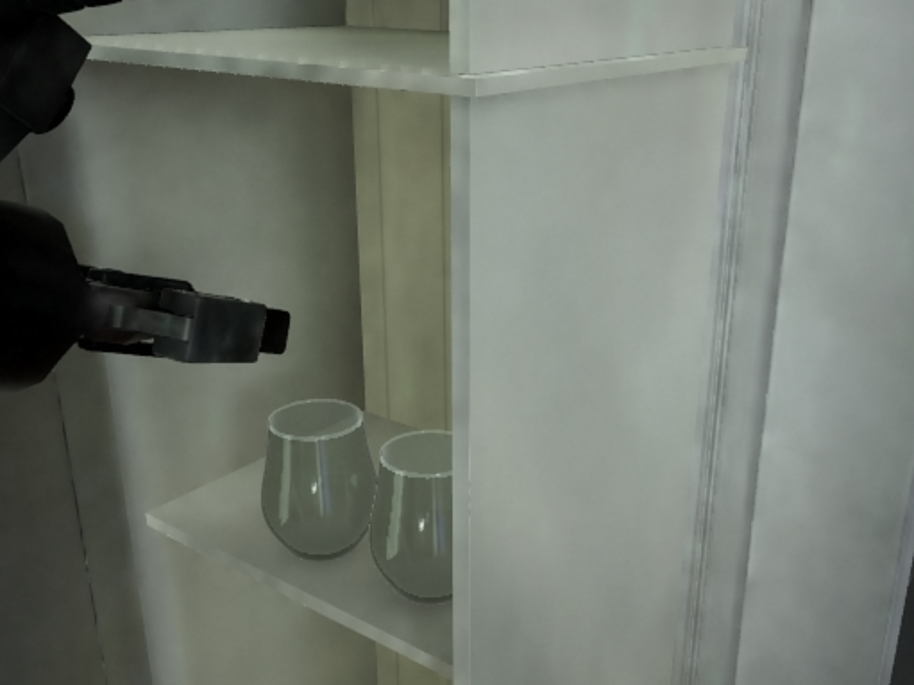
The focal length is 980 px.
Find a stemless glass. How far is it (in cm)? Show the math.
Location: (303, 465)
Endpoints: (319, 398), (319, 561)
Apparent size = 561 - 398 = 163 px
Actual size ≈ 12.2 cm
Distance = focal length * actual size / apparent size = 980 * 12.2 / 163 = 73.3 cm
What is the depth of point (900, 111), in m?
0.637
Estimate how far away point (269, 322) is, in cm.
48.0
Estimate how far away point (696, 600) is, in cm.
85.7
